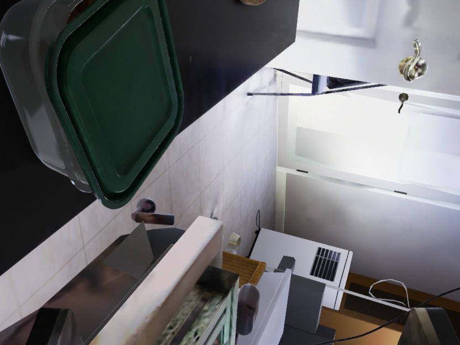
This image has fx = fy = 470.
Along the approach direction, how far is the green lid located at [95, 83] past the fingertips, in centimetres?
9.2 cm along the approach axis.

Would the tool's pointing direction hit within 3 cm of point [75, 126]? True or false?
False

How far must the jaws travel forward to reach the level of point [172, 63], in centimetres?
Close to 15.2 cm.

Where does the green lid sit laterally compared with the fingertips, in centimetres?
Roughly 5.7 cm to the left for the green lid.

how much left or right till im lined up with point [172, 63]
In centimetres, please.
It's 3.3 cm to the left.

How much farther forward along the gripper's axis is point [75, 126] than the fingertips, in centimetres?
7.8 cm in the pointing direction.

